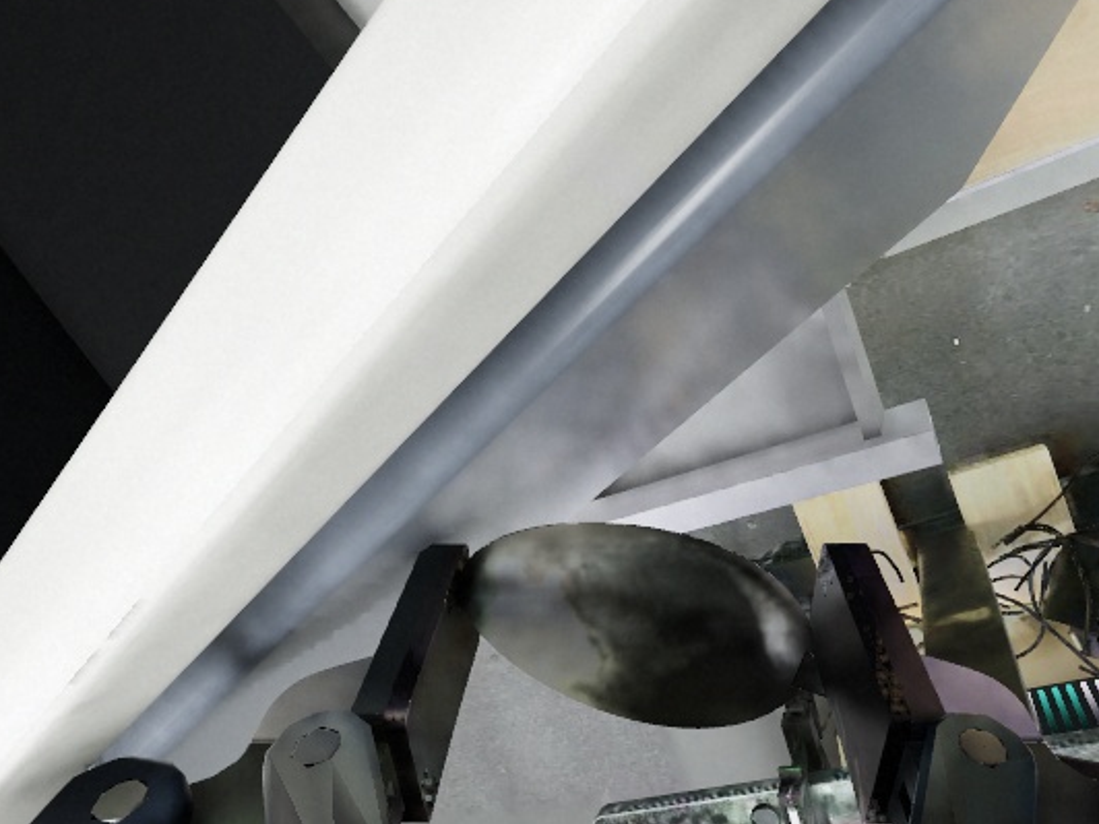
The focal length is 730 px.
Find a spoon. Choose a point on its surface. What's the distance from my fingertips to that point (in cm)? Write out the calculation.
Where the fingertips would meet: pixel (644, 570), depth ≈ 13.3 cm
Spoon: pixel (653, 595), depth ≈ 12.9 cm
Ahead = object depth − fingertip depth = 12.9 − 13.3 = -0.4 cm
Right of the fingertips ≈ 0.2 cm
Down from the fingertips ≈ 0.4 cm
Distance = √(ahead² + right² + down²) = √((-0.4)² + 0.2² + 0.4²) = 0.6 cm
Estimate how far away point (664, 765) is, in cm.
149.8
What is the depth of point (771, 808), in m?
0.521
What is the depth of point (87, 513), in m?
0.056
